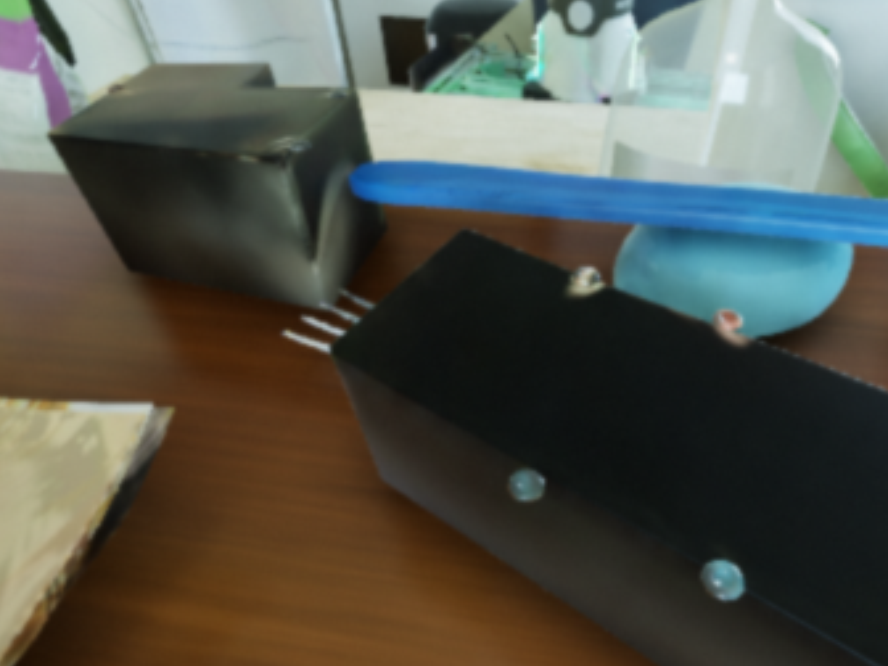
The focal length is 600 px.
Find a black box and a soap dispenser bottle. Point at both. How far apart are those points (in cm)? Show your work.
Black box: pixel (191, 199), depth ≈ 16.4 cm
Soap dispenser bottle: pixel (704, 104), depth ≈ 27.3 cm
Gap across the image ≈ 18.9 cm
Depth gap = 27.3 − 16.4 = 10.9 cm
Distance = √(gap across the image² + depth gap²) = √(18.9² + 10.9²) = 21.8 cm
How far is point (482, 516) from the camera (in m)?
0.113
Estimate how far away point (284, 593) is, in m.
0.119
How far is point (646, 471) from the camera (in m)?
0.086
